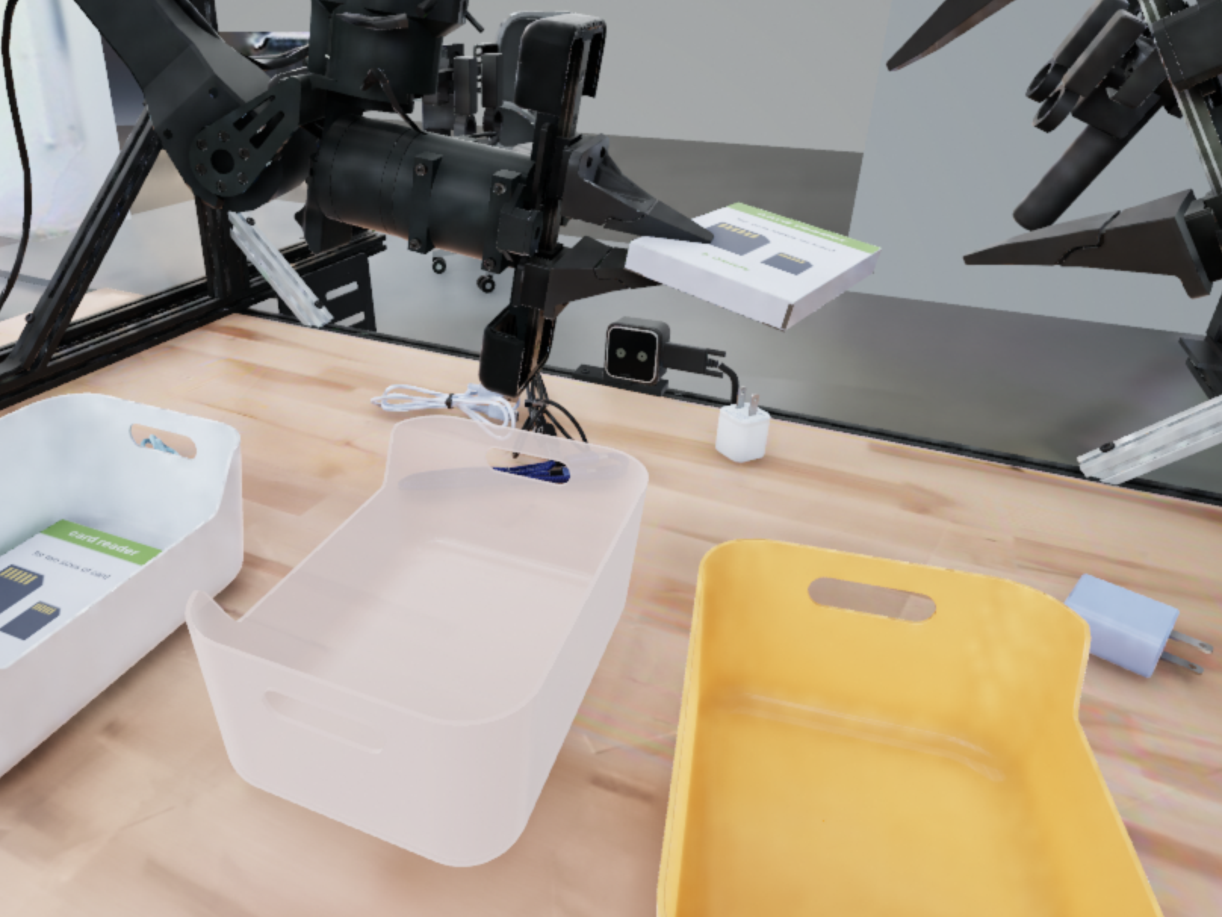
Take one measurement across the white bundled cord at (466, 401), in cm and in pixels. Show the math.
Physical size ≈ 10.1 cm
Endpoints: (384, 390), (517, 408)
Apparent size = sqrt((517 - 384)^2 + (408 - 390)^2) = 134 px
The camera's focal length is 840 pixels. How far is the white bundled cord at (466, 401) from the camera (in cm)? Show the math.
Depth = focal length * physical size / apparent size = 840 * 10.1 / 134 = 63.3 cm
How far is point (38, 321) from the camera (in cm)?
66.9
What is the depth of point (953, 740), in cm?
35.0
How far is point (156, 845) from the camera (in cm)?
31.2
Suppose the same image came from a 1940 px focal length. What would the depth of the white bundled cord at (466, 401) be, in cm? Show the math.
Depth = focal length * physical size / apparent size = 1940 * 10.1 / 134 = 146.2 cm
